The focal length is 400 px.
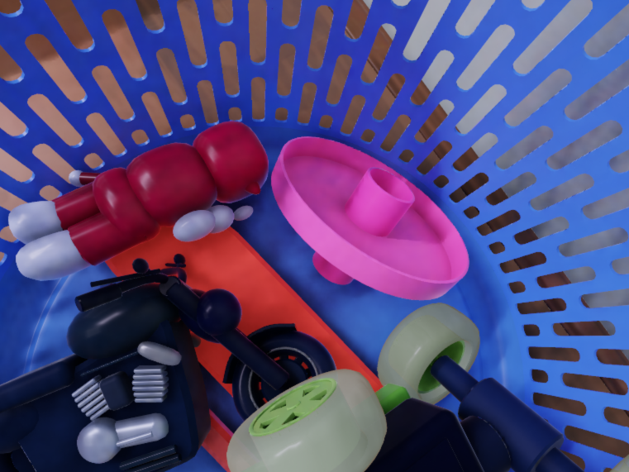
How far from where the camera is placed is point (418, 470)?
17.4 centimetres

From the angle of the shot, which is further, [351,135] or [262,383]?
[351,135]

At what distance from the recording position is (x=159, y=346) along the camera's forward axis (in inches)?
8.29

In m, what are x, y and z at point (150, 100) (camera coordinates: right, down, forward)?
(-0.125, -0.104, 0.317)

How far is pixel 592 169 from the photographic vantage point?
0.692ft

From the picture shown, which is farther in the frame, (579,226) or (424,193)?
(424,193)

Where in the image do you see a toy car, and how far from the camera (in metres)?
(371,457), 0.157 metres

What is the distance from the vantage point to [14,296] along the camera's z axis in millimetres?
265

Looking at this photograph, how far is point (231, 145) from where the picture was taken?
247mm

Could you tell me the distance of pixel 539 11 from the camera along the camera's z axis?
0.182m

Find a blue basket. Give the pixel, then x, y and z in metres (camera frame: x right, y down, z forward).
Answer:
[25,340], at (-0.189, 0.069, 0.265)

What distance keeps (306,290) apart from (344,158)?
10.6 cm

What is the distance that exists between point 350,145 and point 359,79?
0.065 m

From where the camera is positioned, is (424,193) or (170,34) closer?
(170,34)

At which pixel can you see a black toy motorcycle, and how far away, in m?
(127, 332), 0.209 m

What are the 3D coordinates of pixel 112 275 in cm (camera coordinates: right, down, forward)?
(-13.8, 2.8, 27.8)

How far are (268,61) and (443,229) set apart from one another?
0.166 metres

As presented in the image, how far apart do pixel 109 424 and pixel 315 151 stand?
213mm

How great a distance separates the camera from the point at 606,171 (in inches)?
8.09

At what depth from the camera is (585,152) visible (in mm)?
278
